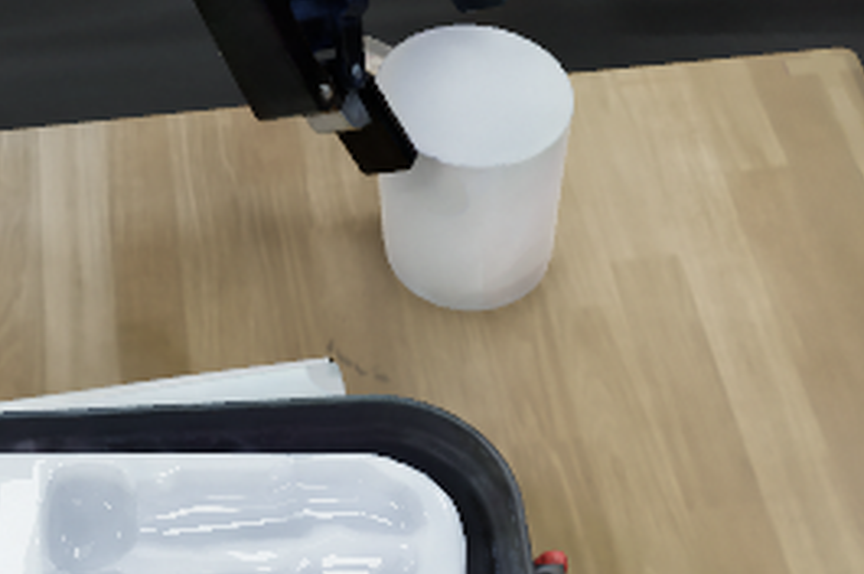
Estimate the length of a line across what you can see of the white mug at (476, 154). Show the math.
True size: about 10.6 cm
Endpoints: (464, 26), (492, 309)
Size in the image = sqrt((492 - 464)^2 + (309 - 26)^2) = 284 px
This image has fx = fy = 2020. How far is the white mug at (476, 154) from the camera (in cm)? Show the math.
Distance = focal length * true size / size in the image = 2020 * 10.6 / 284 = 75.4 cm
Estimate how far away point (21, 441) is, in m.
0.543
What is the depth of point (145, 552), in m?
0.508
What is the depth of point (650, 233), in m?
0.777
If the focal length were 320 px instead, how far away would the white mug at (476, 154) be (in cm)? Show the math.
Distance = focal length * true size / size in the image = 320 * 10.6 / 284 = 11.9 cm
